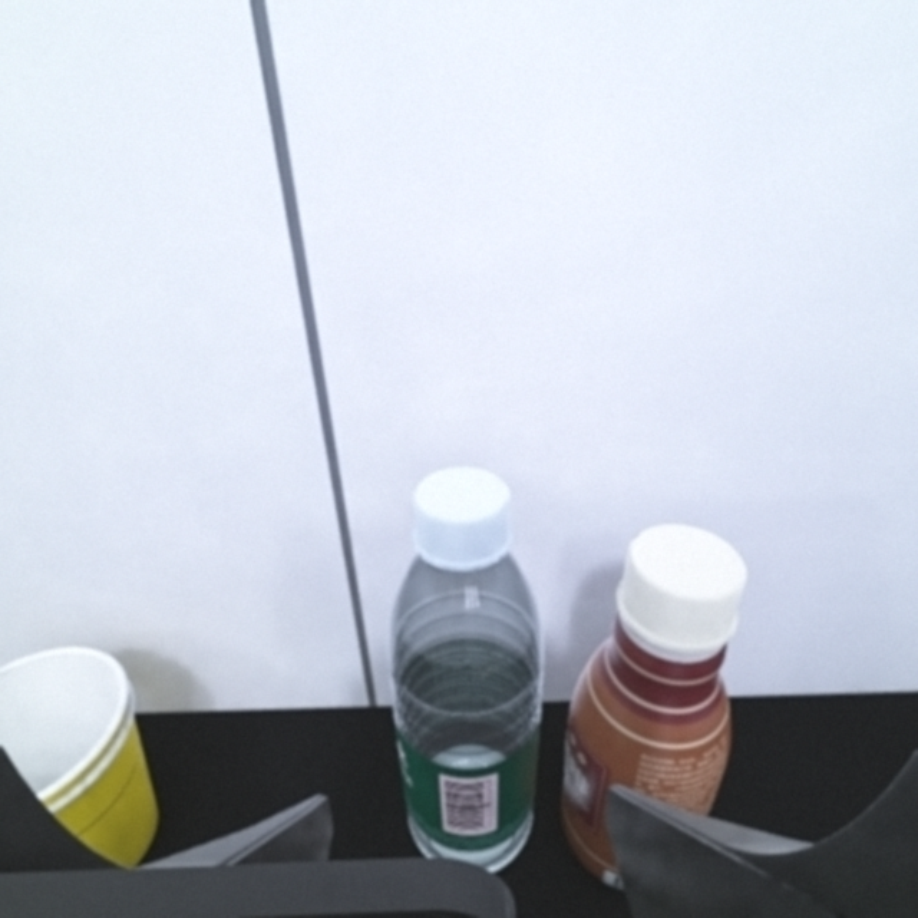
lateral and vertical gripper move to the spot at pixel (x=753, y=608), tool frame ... Right by 149 millimetres; down by 46 millimetres
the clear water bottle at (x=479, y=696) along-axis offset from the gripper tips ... 46 millimetres
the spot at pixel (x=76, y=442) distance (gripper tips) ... 207 millimetres
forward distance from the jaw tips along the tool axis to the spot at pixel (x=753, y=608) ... 144 millimetres
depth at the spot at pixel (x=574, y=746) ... 229 millimetres
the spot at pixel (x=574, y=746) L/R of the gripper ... Right
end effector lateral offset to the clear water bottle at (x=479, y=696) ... Right by 5 millimetres
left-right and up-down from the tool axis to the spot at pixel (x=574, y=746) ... Right by 44 millimetres; down by 55 millimetres
